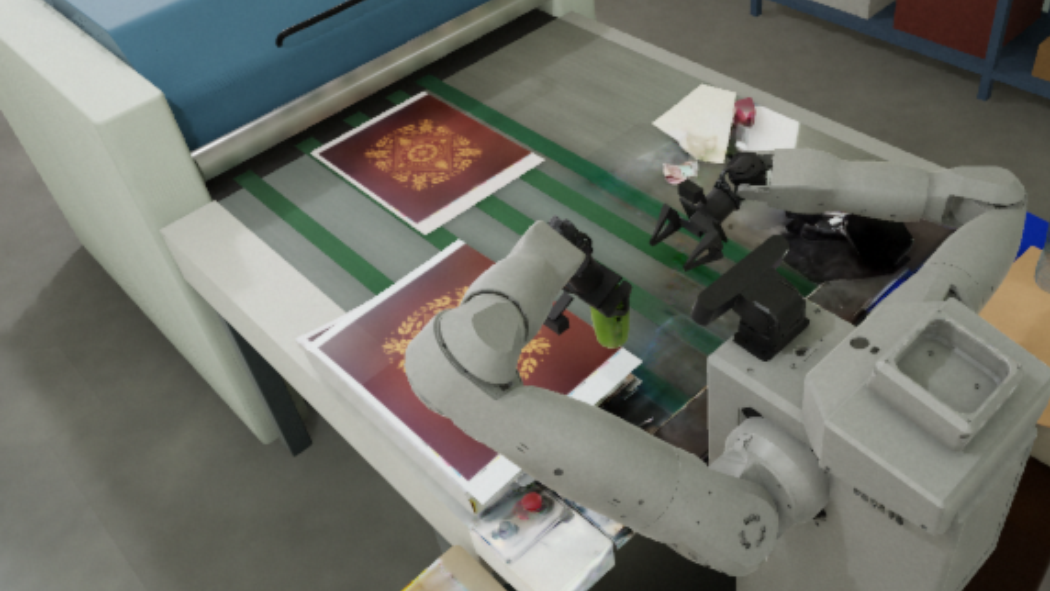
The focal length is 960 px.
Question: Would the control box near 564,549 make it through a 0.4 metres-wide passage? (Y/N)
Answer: Y.

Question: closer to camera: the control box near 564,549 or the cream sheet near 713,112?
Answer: The closer one is the control box.

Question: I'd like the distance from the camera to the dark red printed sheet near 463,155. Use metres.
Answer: The camera is 2.50 metres from the dark red printed sheet near 463,155.

